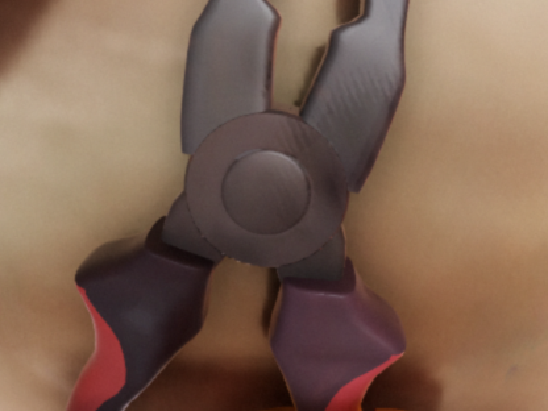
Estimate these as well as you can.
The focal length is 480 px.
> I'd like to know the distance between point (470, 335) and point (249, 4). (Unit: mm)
89 mm
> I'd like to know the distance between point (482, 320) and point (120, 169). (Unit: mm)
90 mm
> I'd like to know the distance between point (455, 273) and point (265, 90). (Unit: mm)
60 mm
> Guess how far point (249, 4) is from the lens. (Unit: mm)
68 mm
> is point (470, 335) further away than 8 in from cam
no
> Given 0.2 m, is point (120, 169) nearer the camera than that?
yes
